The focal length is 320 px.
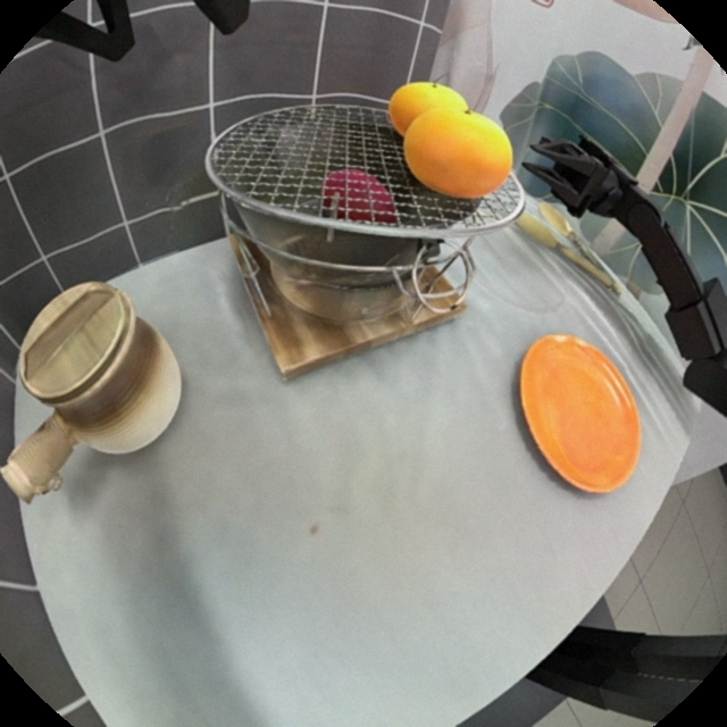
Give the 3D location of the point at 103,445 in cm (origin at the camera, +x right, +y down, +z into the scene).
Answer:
(-19.4, 6.2, 17.9)

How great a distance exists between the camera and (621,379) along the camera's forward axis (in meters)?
0.329

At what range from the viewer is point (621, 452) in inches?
11.25

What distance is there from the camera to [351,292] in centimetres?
25.8

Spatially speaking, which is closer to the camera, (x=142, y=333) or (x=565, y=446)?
(x=142, y=333)

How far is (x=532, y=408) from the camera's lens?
0.983ft

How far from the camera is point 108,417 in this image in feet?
0.551

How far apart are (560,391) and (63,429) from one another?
1.564ft

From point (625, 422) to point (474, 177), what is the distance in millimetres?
357

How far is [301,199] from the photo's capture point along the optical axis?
31.8 cm

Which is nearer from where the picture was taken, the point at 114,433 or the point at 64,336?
the point at 64,336

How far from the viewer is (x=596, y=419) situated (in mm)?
310

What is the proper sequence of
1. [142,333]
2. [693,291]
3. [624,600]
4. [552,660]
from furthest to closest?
[624,600]
[552,660]
[693,291]
[142,333]

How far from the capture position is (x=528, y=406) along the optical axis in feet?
0.974

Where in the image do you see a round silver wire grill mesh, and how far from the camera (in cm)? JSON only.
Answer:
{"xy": [300, 216], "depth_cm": 14.9}

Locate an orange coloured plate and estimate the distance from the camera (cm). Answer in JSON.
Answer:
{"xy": [569, 400], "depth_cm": 31.8}

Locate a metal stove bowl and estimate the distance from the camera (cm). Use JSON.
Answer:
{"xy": [300, 270], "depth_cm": 24.0}

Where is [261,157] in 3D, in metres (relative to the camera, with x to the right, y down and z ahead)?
(-0.103, -0.208, 0.266)

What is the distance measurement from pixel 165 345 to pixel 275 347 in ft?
0.315

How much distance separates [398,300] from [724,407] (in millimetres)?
500
